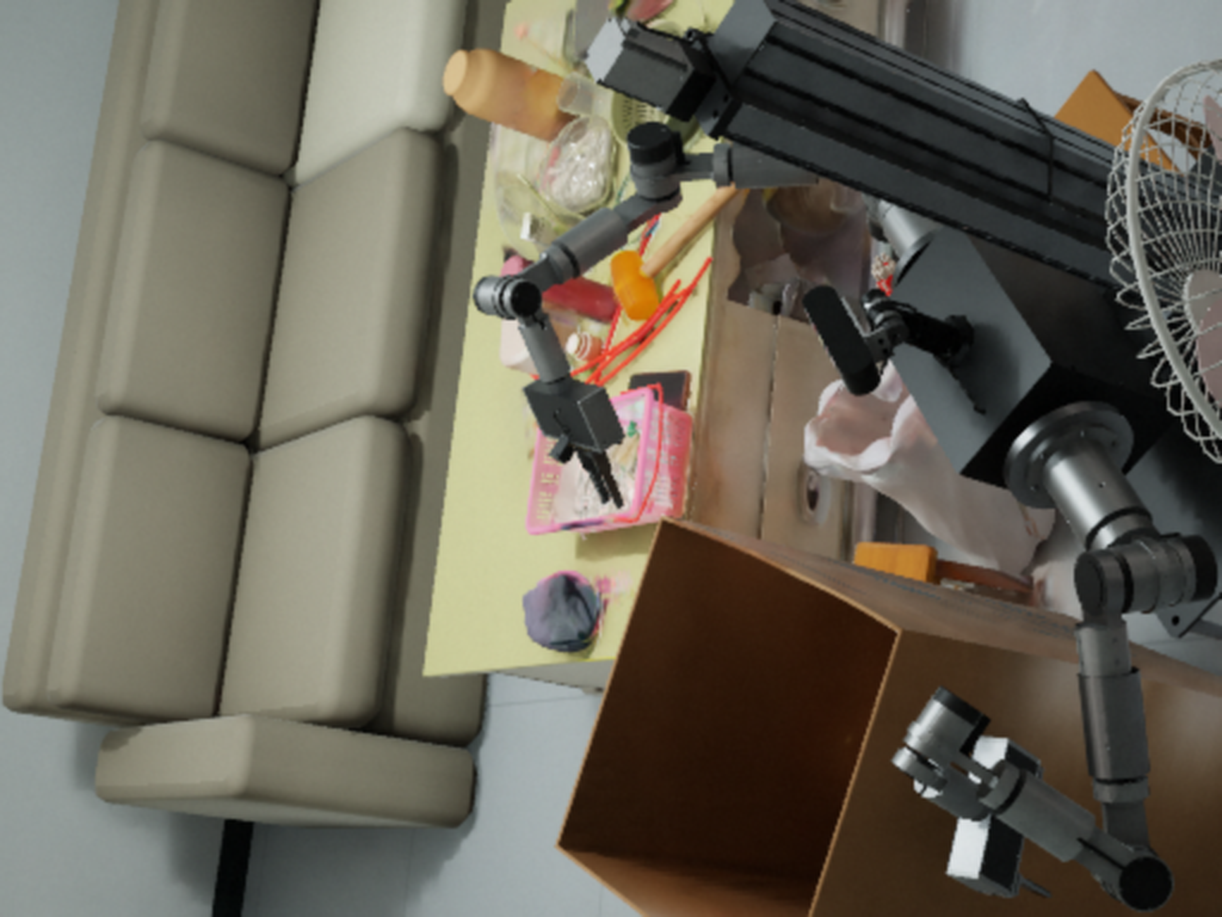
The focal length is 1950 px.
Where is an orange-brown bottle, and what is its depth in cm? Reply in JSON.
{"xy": [492, 96], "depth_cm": 352.9}
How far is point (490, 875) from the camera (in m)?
4.269
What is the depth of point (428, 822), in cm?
431.4
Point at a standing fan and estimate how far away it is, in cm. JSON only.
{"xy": [1201, 280], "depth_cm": 173.9}
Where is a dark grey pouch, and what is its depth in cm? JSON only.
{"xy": [569, 619], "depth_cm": 324.2}
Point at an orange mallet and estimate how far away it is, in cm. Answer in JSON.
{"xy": [624, 278], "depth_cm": 329.5}
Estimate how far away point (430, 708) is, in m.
4.324
